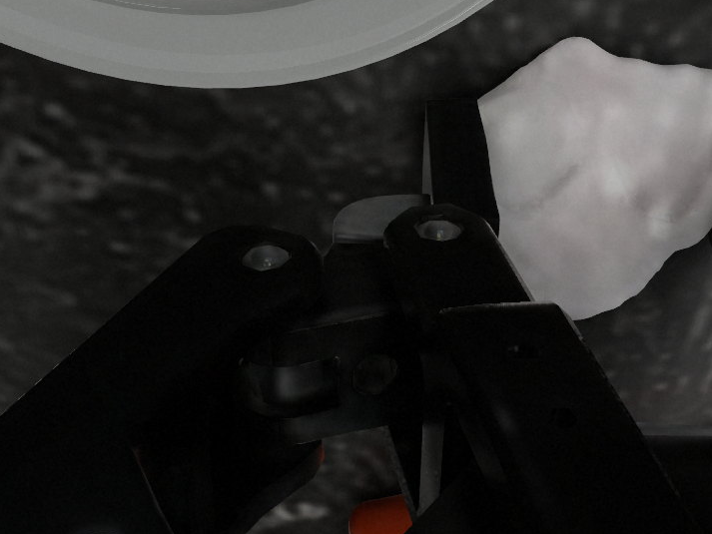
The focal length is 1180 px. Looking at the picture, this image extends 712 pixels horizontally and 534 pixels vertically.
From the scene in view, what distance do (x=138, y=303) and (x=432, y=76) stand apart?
0.069 m

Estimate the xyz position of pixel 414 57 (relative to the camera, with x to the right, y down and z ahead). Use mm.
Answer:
(8, -29, 164)

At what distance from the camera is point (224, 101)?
0.556 feet

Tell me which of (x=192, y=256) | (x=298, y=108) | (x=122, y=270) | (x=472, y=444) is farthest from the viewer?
(x=122, y=270)

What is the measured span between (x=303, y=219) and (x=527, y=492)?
105 mm

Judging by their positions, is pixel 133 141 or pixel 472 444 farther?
pixel 133 141

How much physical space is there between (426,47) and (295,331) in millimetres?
59

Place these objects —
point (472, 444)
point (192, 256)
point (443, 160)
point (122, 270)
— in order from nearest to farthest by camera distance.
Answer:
point (472, 444) < point (192, 256) < point (443, 160) < point (122, 270)

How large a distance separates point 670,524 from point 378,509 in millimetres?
146

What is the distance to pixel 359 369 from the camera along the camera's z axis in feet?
0.426

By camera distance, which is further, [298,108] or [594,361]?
[298,108]

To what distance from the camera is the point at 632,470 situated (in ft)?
0.282

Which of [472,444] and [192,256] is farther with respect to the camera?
[192,256]

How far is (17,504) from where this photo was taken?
0.088 meters

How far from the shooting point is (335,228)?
137 mm

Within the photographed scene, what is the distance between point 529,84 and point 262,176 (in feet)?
0.142

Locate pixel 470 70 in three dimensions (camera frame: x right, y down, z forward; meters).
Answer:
(0.016, -0.027, 0.165)

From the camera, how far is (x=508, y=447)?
0.088m

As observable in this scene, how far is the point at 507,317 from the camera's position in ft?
0.337

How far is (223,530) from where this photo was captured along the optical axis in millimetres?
117

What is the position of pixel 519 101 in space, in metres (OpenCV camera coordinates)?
(0.022, -0.022, 0.159)

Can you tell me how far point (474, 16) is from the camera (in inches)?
6.26

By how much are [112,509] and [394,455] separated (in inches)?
1.88
